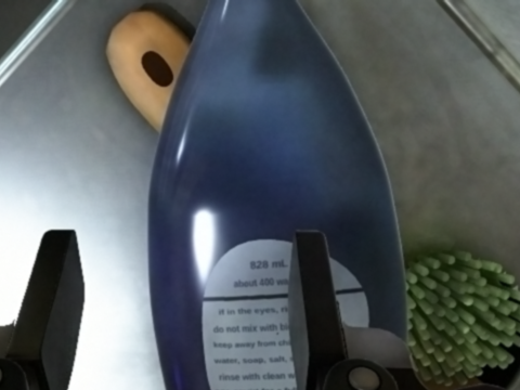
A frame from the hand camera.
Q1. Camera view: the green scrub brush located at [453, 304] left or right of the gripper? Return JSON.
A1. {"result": "right"}

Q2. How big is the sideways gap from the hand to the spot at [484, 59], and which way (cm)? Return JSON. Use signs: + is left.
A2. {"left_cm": -13.3}

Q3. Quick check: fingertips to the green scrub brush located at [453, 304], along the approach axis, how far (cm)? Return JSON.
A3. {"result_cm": 9.1}

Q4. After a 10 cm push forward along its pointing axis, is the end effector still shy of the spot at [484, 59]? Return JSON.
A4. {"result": true}

